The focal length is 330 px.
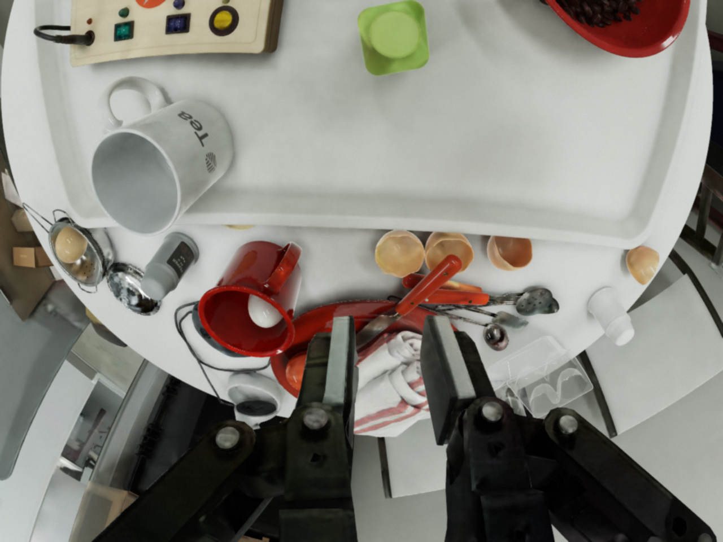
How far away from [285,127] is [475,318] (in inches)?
11.57

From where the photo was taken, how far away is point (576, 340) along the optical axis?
0.403 m

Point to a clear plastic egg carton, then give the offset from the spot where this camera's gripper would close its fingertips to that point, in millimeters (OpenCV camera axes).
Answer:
(550,380), offset (267, 137, 299)

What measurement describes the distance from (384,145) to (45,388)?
0.762 m

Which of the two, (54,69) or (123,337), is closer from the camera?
(54,69)

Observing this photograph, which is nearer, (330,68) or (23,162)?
(330,68)

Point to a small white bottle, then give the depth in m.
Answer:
(606, 298), 0.330 m

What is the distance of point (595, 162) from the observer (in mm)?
246

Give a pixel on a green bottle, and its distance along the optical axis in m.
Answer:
(395, 32), 0.109 m

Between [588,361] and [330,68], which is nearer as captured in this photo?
[330,68]

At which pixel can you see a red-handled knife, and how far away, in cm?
(440, 271), 27.8 cm

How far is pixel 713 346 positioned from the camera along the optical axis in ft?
1.636

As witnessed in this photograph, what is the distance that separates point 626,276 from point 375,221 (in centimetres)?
34.0

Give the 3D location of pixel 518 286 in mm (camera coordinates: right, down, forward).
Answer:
(179, 18, 345)

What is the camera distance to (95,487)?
19.91 inches

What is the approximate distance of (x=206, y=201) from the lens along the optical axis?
10.82 inches

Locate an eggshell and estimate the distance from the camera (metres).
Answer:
[405,254], 0.314 metres

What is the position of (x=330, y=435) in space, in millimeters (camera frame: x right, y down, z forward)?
(-6, 34, 62)

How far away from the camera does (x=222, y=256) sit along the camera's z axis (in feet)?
1.094

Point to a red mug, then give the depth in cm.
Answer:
[248, 266], 28.1 cm

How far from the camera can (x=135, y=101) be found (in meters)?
0.224

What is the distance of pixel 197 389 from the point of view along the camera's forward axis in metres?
0.774

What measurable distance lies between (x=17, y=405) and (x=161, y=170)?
25.95 inches
